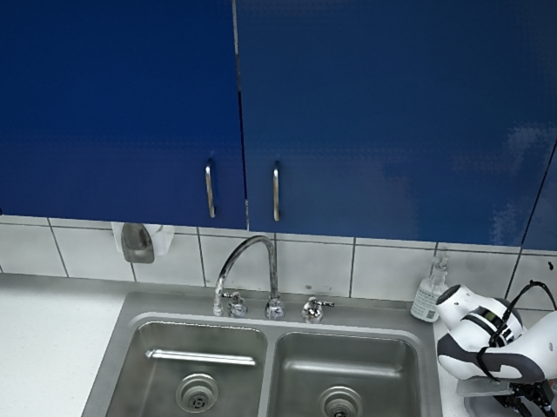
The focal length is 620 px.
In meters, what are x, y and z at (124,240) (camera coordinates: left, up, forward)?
(0.375, -0.078, 1.509)

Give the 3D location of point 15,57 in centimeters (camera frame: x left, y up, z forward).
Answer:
(38.7, 22.2, 90.9)

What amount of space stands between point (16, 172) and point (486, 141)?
30.07 inches

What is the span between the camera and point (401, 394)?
5.313ft

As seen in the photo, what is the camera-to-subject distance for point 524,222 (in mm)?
1014

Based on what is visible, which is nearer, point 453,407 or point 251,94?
point 251,94

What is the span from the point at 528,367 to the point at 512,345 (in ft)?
0.16

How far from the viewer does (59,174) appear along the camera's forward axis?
1.05m

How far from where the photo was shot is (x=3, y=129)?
99.6cm

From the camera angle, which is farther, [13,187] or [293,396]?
[293,396]

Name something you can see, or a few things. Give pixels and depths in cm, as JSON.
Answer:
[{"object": "faucet spout", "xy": [220, 310], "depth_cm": 141.2}]

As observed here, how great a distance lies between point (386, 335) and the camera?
5.320 feet

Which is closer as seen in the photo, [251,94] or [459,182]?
[251,94]

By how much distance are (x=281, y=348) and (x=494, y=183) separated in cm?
85.4

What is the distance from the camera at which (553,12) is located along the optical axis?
79.3 cm

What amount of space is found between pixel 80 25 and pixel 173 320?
3.209 feet

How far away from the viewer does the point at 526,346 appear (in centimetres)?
104.0

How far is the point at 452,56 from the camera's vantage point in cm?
84.3
